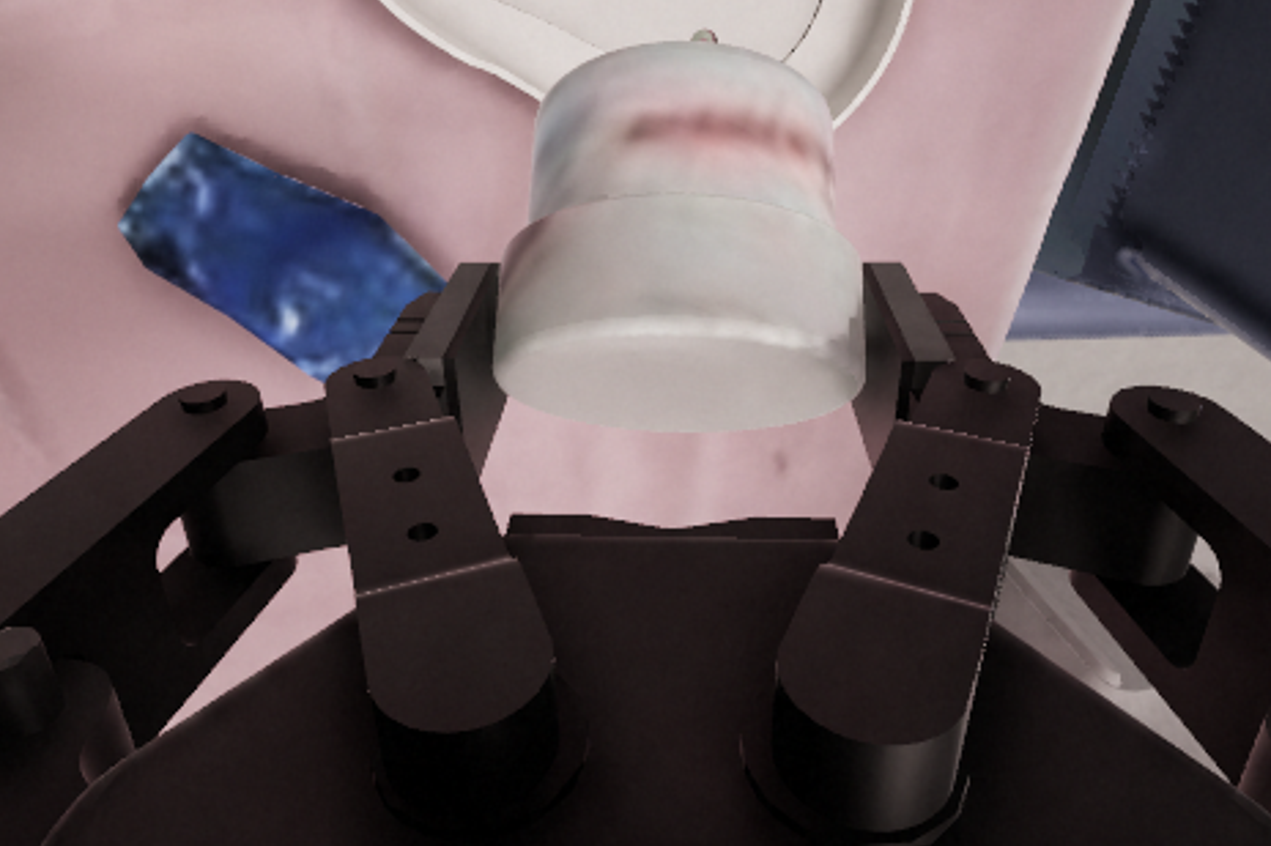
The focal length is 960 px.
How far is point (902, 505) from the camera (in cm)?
8.1
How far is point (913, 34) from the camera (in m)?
0.30
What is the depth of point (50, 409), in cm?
30.2
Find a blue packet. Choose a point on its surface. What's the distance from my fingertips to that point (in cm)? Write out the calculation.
Where the fingertips would meet: at (678, 324), depth ≈ 15.4 cm
Blue packet: at (338, 253), depth ≈ 27.5 cm
Forward = object depth - fingertip depth = 27.5 - 15.4 = 12.1 cm
Right of the fingertips ≈ -9.1 cm
Down from the fingertips ≈ -2.6 cm
Total distance = √(forward² + right² + down²) = √(12.1² + (-9.1)² + (-2.6)²) = 15.4 cm
